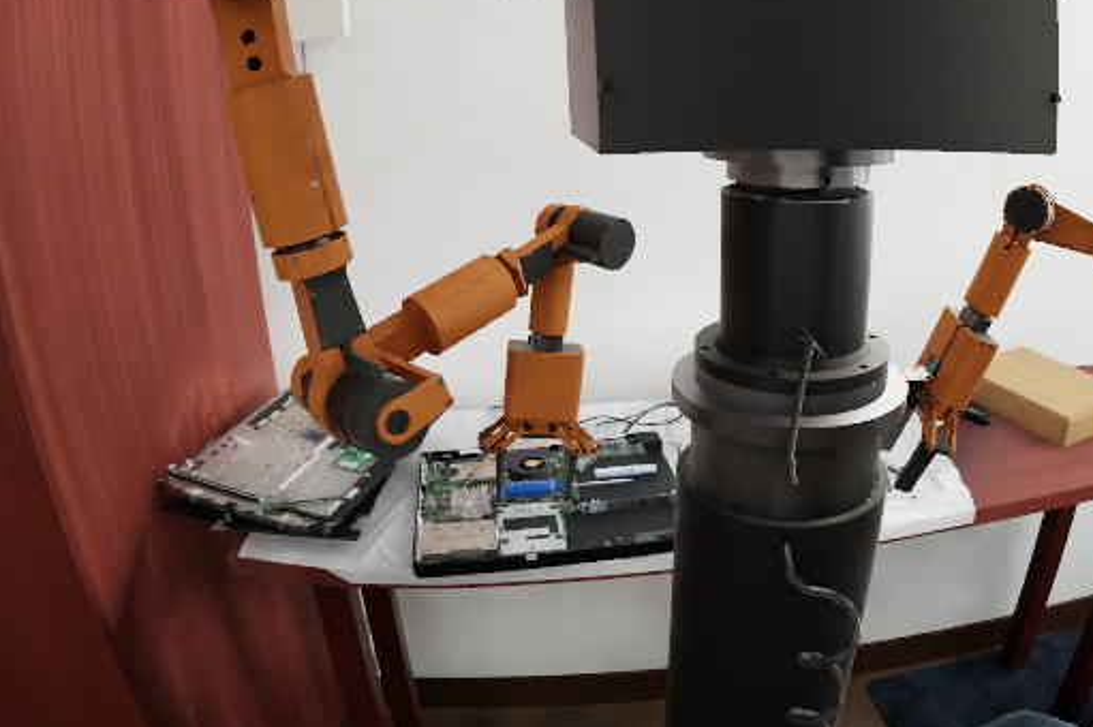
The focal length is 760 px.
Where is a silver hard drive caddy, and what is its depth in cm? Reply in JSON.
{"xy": [516, 531], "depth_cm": 85.0}
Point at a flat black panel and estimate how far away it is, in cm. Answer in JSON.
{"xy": [240, 518], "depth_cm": 88.2}
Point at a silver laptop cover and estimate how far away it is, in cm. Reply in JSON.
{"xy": [249, 447], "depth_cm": 97.7}
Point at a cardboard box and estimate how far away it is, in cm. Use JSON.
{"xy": [1059, 405], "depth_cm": 97.4}
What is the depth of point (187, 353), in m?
0.996
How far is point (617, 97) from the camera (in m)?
0.354
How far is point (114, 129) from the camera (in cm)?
81.7
